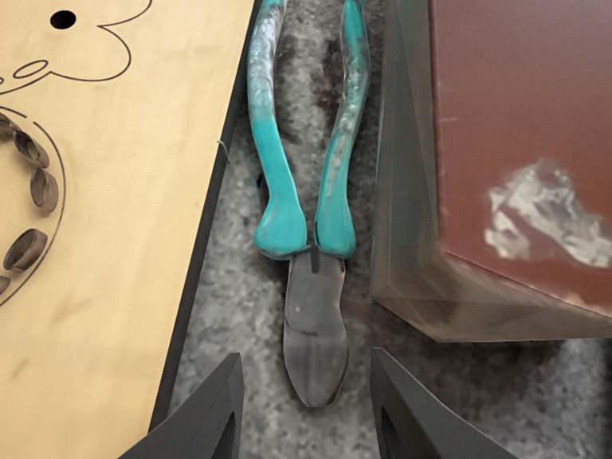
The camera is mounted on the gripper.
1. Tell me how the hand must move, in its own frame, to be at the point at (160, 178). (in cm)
4.9 cm to the left, 4.2 cm up and 4.6 cm forward
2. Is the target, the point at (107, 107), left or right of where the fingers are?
left
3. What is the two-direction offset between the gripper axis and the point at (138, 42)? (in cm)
6.4 cm to the left and 8.6 cm up
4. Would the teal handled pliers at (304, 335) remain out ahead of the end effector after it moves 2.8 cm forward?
no
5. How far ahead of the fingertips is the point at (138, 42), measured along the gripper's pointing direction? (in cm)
around 8.4 cm
